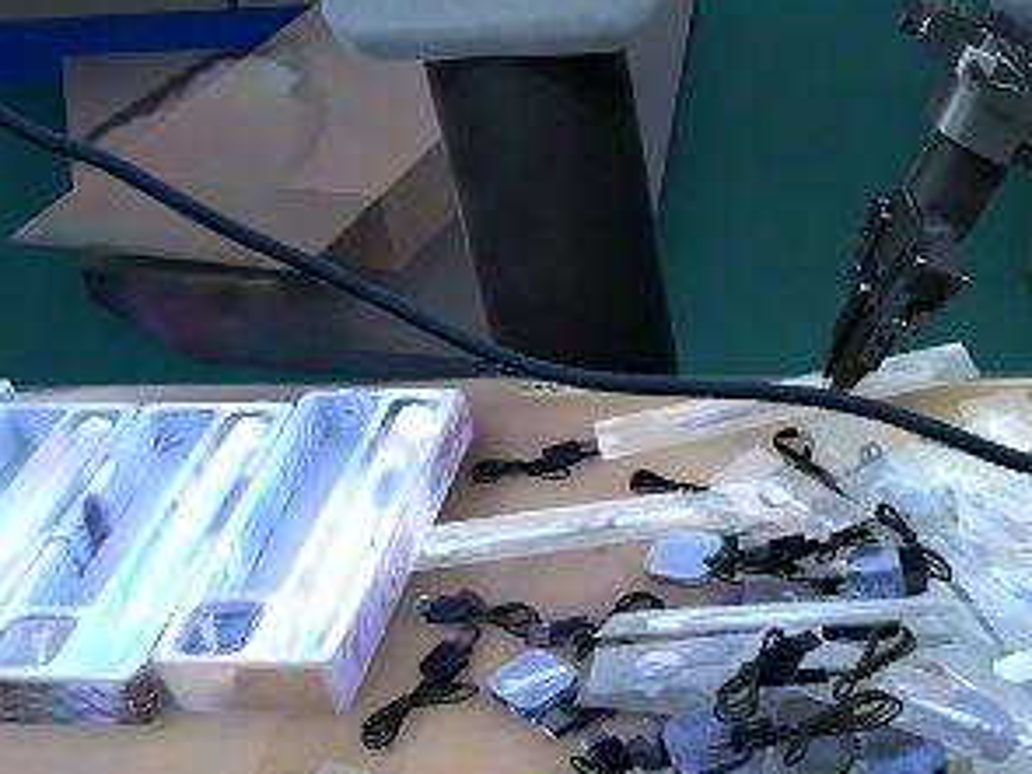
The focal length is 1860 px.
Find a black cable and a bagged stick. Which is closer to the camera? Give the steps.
Black cable: pixel (711, 390), depth ≈ 64.1 cm
Bagged stick: pixel (897, 607), depth ≈ 94.2 cm
Compare the depths: 64.1 < 94.2
Closer to the camera: black cable
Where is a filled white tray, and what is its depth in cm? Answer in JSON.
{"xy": [355, 481], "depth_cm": 111.4}
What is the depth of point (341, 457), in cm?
118.2
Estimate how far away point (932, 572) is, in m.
0.919
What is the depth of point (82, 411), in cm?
120.3
